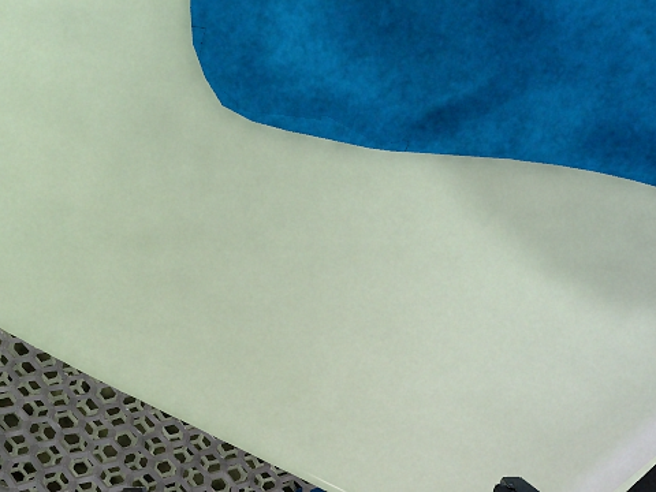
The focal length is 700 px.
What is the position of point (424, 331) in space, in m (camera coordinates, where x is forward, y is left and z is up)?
(0.237, -0.032, -0.029)

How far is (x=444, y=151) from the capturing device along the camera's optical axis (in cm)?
20.7

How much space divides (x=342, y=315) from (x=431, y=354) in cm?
3.5

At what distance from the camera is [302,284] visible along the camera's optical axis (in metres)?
0.226

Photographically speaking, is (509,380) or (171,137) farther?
(509,380)

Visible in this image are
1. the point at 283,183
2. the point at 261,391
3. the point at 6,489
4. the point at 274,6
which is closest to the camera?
the point at 274,6

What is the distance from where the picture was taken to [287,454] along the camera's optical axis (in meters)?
0.257

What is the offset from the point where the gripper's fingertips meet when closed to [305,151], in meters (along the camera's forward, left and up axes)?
(0.112, 0.005, 0.066)

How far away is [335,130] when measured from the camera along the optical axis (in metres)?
0.203

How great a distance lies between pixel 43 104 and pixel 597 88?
0.158 m

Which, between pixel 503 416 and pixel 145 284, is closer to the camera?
pixel 145 284

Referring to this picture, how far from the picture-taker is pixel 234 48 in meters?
0.190

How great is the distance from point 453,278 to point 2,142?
14.5 centimetres

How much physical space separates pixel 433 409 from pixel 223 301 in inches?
3.38

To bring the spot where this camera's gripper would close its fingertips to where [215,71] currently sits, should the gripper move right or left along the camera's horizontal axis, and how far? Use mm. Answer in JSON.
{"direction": "left", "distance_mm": 30}

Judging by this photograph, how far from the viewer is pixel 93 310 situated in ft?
0.743

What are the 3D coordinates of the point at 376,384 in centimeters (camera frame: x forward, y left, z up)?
(24.5, -1.7, -4.9)

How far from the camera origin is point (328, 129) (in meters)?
0.202

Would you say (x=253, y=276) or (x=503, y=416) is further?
(x=503, y=416)

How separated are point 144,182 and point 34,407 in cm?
60.8

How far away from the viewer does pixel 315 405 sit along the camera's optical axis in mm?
248

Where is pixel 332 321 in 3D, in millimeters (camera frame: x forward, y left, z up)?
(233, -2, -25)

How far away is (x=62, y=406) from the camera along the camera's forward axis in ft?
1.595

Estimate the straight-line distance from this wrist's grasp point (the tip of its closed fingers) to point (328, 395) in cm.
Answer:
15.3

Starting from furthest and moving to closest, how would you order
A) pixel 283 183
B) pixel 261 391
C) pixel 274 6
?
pixel 261 391, pixel 283 183, pixel 274 6

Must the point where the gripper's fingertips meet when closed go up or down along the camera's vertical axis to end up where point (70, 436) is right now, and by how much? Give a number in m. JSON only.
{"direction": "down", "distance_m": 0.179}

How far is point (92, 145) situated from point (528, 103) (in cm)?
12.7
